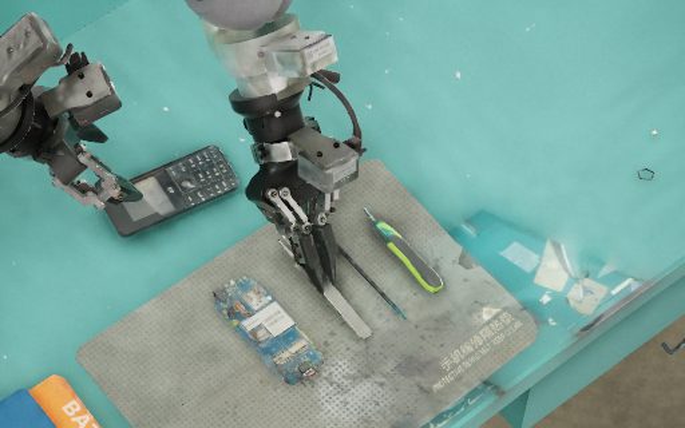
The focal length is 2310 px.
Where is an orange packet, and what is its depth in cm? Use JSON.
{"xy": [55, 388], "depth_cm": 203.6}
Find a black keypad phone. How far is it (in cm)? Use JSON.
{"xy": [166, 201], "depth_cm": 215.1}
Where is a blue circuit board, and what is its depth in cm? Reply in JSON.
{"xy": [262, 314], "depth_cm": 210.0}
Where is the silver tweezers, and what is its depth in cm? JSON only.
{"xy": [356, 323], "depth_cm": 209.3}
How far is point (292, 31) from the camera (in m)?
2.004
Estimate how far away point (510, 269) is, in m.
2.145
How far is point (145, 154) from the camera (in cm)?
219.9
